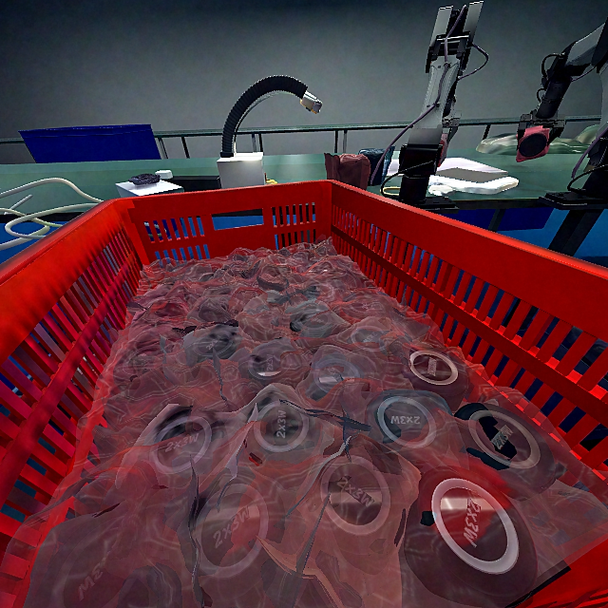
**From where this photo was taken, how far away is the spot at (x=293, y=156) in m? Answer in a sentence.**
Measured from the camera, the spot at (x=293, y=156) is 1.524m away.

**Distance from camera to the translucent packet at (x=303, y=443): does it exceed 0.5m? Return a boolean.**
false

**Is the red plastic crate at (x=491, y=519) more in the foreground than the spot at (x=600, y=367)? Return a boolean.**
true

